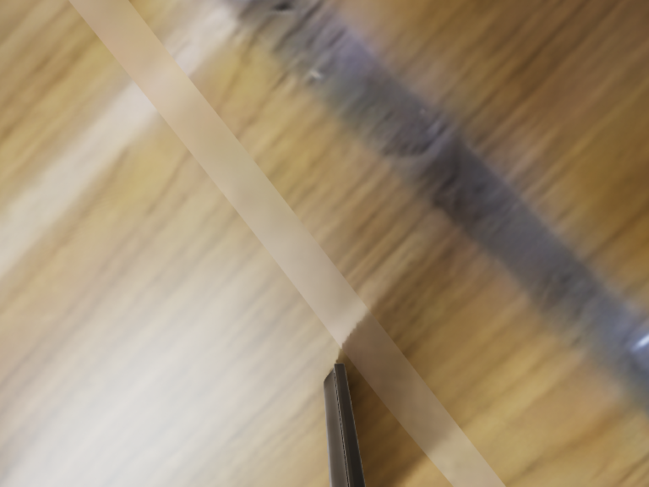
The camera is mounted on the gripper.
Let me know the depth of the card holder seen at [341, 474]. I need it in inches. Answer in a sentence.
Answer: From where the picture was taken, the card holder seen at [341, 474] is about 7 inches away.
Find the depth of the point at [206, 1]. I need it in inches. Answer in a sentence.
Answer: The point at [206, 1] sits 9 inches from the camera.
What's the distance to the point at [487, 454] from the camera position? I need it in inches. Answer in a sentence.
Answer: The point at [487, 454] appears at a camera distance of 10 inches.
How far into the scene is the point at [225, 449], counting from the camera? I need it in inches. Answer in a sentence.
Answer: Measured from the camera, the point at [225, 449] is 10 inches away.
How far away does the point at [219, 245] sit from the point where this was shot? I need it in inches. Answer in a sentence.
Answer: The photo places the point at [219, 245] at a depth of 9 inches.
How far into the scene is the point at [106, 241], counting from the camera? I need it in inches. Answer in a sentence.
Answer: The depth at the point at [106, 241] is 9 inches.
